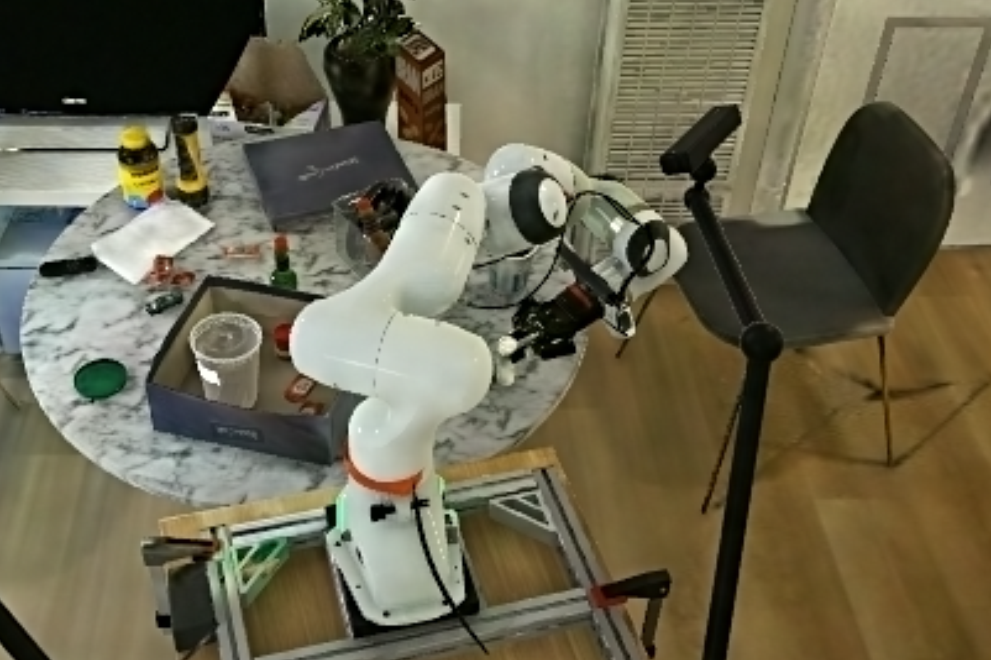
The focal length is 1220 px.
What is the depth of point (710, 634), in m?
1.457
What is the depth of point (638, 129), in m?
3.104
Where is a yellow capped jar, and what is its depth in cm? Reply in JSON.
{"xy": [144, 164], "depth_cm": 240.4}
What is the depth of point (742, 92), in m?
3.055
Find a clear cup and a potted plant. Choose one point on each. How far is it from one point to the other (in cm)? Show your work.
Clear cup: pixel (216, 339), depth ≈ 202.3 cm
Potted plant: pixel (366, 48), depth ≈ 266.7 cm
Difference across the image ≈ 63.5 cm
Depth difference = 266.7 - 202.3 = 64.4 cm
Straight-line distance = sqrt(difference across the image^2 + depth difference^2) = sqrt(63.5^2 + 64.4^2) = 90.4 cm
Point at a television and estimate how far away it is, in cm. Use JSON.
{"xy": [3, 35], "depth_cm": 281.3}
